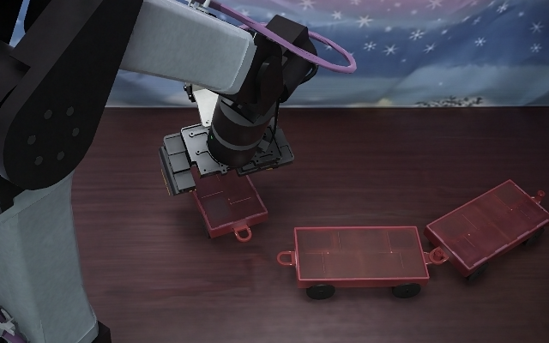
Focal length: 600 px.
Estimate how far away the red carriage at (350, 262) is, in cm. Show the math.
Actual span ≈ 17.8 cm
Endpoints: (279, 264), (430, 261)
Span in the image = √((430 - 279)² + (264 - 261)²) = 151 px
Distance = focal length × actual span / span in the image = 600 × 17.8 / 151 = 70.7 cm
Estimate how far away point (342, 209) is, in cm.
79.6
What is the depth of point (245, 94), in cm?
51.7
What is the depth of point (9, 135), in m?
0.285
